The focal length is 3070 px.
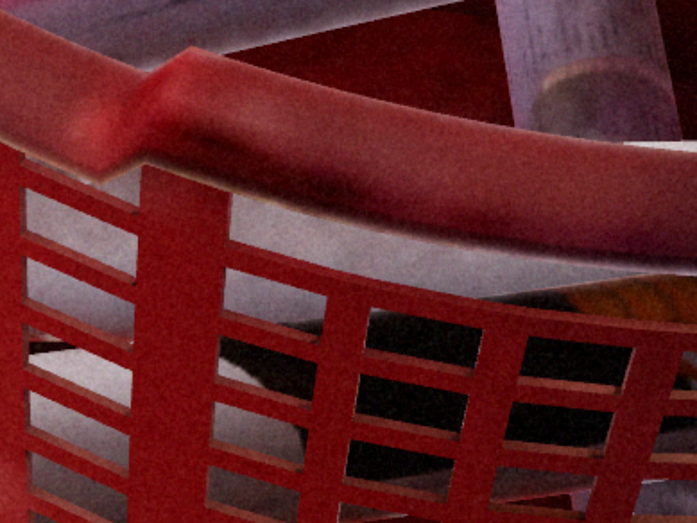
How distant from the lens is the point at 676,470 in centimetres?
55.1

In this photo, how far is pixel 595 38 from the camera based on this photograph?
3.080ft

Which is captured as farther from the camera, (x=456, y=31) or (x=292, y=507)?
(x=456, y=31)

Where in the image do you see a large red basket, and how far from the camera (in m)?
(438,120), 0.482 m

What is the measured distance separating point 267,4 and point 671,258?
28.8 centimetres

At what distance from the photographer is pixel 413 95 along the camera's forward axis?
0.991 m

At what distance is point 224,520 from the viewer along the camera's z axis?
584mm

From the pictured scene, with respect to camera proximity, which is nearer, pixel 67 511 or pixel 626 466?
pixel 626 466

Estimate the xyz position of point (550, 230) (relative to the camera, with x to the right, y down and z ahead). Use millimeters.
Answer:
(31, -5, 475)

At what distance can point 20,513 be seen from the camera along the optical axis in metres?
0.614

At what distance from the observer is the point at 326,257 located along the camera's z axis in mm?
818

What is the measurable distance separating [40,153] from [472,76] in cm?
51.1

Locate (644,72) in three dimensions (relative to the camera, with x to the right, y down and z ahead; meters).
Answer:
(0.090, -0.057, 0.934)

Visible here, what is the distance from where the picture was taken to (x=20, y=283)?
55.8cm

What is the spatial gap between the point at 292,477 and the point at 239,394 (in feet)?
0.074

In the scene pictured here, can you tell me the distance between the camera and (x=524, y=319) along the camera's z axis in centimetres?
52.0

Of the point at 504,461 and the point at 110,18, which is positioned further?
the point at 110,18

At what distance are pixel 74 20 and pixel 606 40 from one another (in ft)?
0.737
